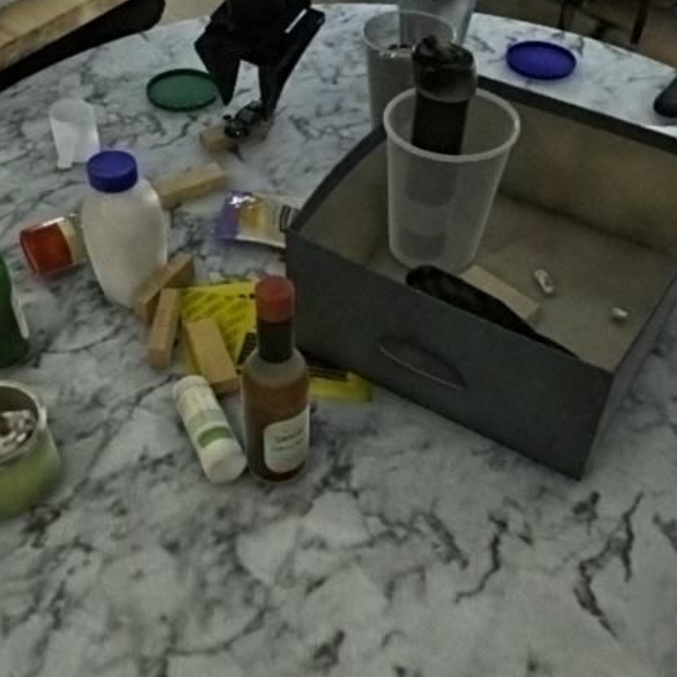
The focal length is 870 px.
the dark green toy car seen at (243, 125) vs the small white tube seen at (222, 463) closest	The small white tube
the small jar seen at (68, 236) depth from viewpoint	78.3 cm
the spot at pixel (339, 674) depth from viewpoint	55.2 cm
